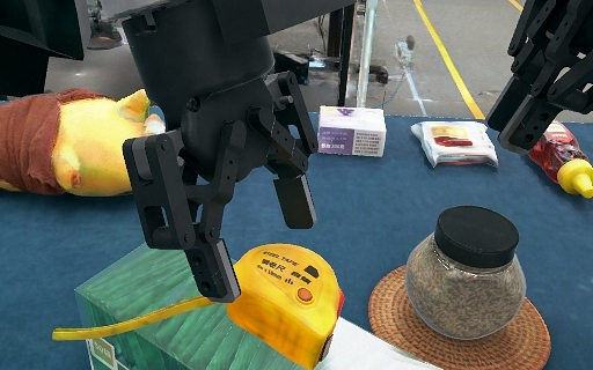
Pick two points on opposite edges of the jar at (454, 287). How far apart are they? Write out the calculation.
Physical span ≈ 9.4 cm
Endpoints: (405, 274), (521, 306)
Span in pixels = √((521 - 405)² + (306 - 274)²) = 120 px
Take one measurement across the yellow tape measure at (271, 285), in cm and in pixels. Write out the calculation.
Physical span ≈ 7.4 cm
Endpoints: (236, 262), (334, 327)
Span in pixels = √((334 - 236)² + (327 - 262)²) = 118 px
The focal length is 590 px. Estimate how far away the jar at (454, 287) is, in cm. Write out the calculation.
Distance = focal length · physical span / span in pixels = 590 · 9.4 / 120 = 46.2 cm
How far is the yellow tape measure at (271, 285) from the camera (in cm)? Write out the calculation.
Distance = focal length · physical span / span in pixels = 590 · 7.4 / 118 = 37.0 cm
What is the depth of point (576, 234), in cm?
64.4
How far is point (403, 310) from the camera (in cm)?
52.8
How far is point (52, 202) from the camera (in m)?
0.649
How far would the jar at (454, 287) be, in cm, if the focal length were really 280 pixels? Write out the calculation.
Distance = focal length · physical span / span in pixels = 280 · 9.4 / 120 = 21.9 cm
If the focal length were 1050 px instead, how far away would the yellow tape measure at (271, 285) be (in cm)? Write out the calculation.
Distance = focal length · physical span / span in pixels = 1050 · 7.4 / 118 = 65.8 cm
